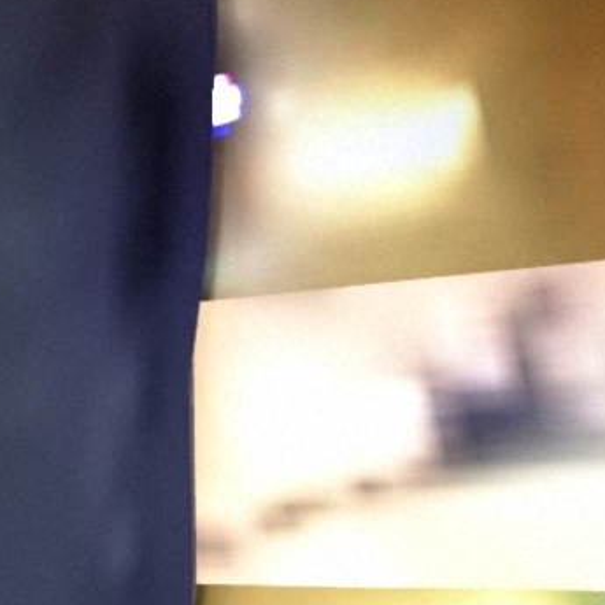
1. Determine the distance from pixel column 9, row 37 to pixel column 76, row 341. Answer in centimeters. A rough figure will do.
4cm
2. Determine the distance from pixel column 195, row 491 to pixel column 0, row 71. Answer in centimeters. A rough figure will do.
6cm
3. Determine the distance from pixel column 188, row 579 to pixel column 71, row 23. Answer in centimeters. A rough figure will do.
8cm
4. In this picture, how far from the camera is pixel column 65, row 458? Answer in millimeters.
144mm
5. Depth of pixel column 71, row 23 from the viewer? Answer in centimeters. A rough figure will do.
13cm
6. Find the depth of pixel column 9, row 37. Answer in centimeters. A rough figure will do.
13cm
